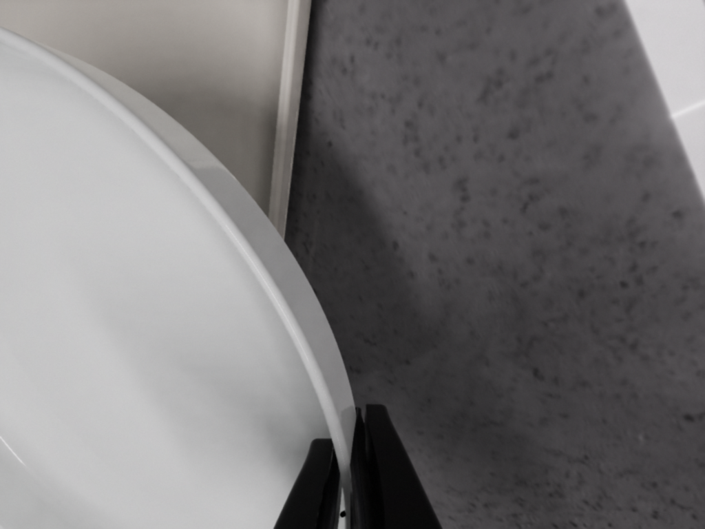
<question>For the spot at [227, 361] and the spot at [355, 57], which is farther from the camera? Use a full sentence.</question>
<answer>Between the spot at [227, 361] and the spot at [355, 57], the greater distance from the camera belongs to the spot at [355, 57].</answer>
<question>For the spot at [454, 268] and the spot at [427, 16], which is farther from the camera? Use a full sentence.</question>
<answer>Between the spot at [454, 268] and the spot at [427, 16], the greater distance from the camera belongs to the spot at [454, 268].</answer>
<question>How far does the camera sit from the spot at [261, 516]? Use a full sentence.</question>
<answer>The distance from the camera to the spot at [261, 516] is 128 millimetres.</answer>
